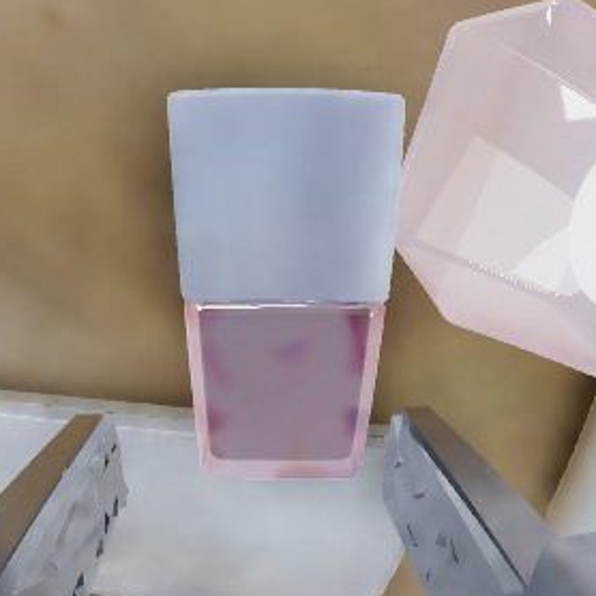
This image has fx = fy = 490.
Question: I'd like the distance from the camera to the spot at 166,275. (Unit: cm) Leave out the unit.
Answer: 8.7

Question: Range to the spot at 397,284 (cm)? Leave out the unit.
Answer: 9.0

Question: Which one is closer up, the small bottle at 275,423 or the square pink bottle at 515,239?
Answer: square pink bottle

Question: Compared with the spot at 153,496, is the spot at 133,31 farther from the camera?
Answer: no

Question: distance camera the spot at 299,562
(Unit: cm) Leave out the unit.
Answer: 11.0

